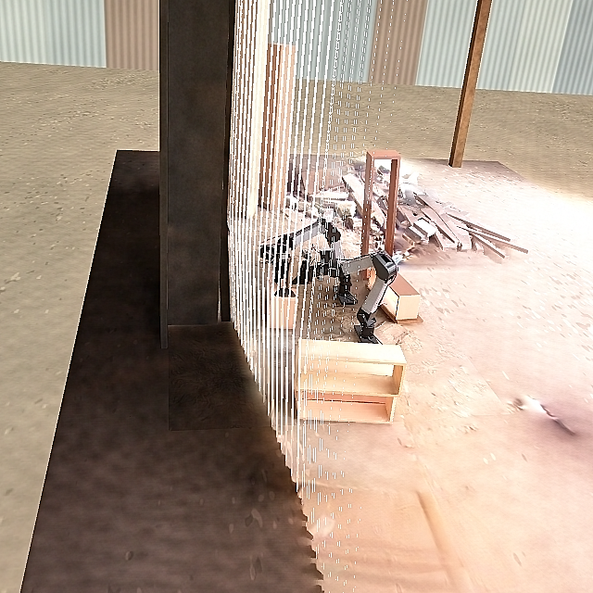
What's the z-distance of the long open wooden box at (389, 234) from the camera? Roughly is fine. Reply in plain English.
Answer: 382 cm.
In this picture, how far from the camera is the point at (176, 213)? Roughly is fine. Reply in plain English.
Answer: About 305 cm from the camera.
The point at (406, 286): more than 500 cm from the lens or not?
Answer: Nope.
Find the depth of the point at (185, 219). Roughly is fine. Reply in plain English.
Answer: I'd say 306 cm.
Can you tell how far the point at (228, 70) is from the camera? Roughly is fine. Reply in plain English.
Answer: That's 285 cm.
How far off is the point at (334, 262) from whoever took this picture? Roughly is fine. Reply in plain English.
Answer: 328 cm or so.
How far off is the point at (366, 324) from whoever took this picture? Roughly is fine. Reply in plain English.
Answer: Maybe 323 cm.
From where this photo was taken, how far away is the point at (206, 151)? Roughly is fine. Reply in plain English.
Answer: Roughly 295 cm.
